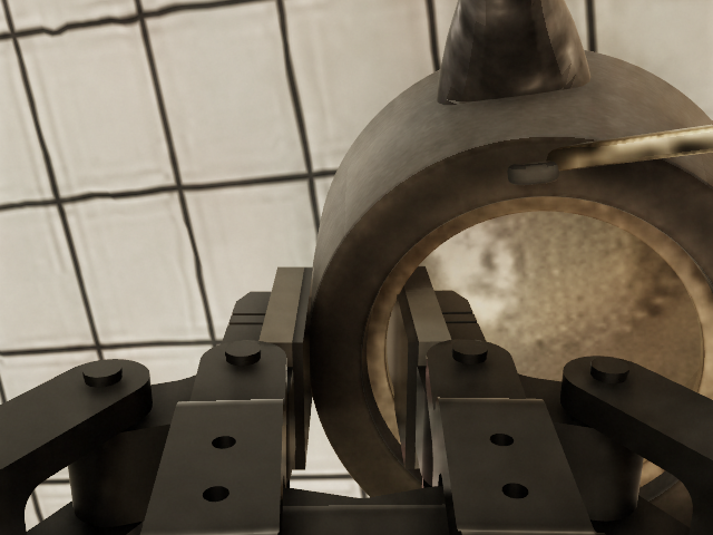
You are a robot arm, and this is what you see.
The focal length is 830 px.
what is distance of pixel <282, 48> to the camera
(Unit: mm) Just the number. 216
distance from camera to pixel <479, 259>, in mm? Just the number. 186
Please tell me the depth of pixel <594, 433> as seen from the camera. (Unit: mm) Just the number. 108
